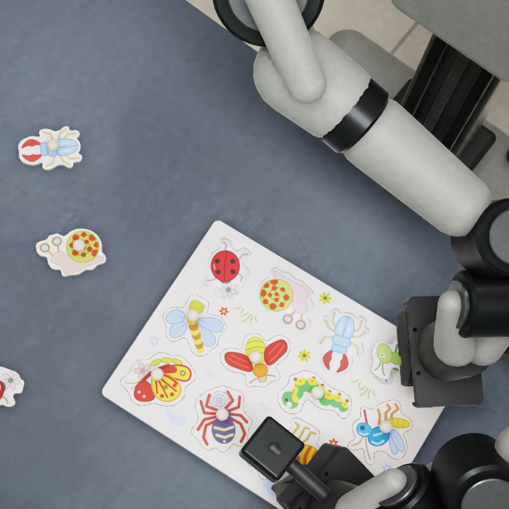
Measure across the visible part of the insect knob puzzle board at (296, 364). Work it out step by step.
True span ≈ 22.1 cm
Endpoints: (225, 475), (342, 293)
Apparent span = √((342 - 225)² + (475 - 293)²) = 216 px
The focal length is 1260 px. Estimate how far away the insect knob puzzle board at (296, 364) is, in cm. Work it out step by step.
Distance from the camera = focal length · true span / apparent span = 1260 · 22.1 / 216 = 128.9 cm
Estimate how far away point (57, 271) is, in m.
1.305
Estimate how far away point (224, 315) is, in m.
1.285
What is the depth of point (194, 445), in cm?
124.2
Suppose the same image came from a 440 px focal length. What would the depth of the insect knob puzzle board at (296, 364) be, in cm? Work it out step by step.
Distance from the camera = focal length · true span / apparent span = 440 · 22.1 / 216 = 45.0 cm
